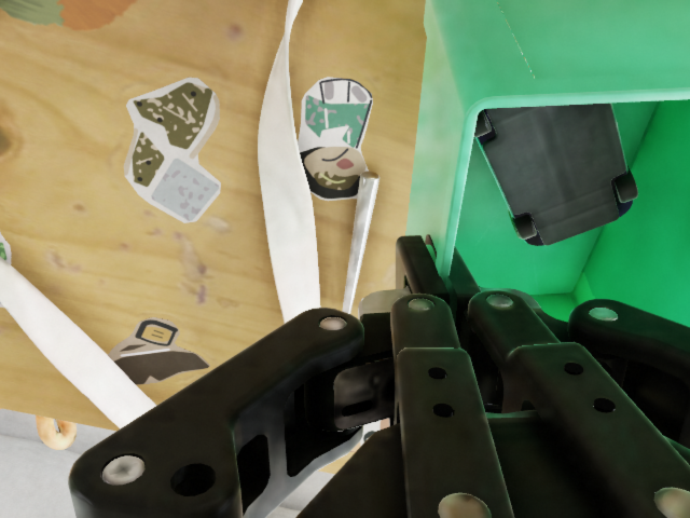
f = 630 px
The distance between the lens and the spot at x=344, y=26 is 9.9 inches.
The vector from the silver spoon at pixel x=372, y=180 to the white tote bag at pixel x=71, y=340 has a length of 6.9 inches.
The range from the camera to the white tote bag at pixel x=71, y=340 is 12.5 inches.
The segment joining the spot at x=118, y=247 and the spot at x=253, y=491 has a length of 9.1 inches.
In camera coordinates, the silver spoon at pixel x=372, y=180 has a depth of 11.2 inches.
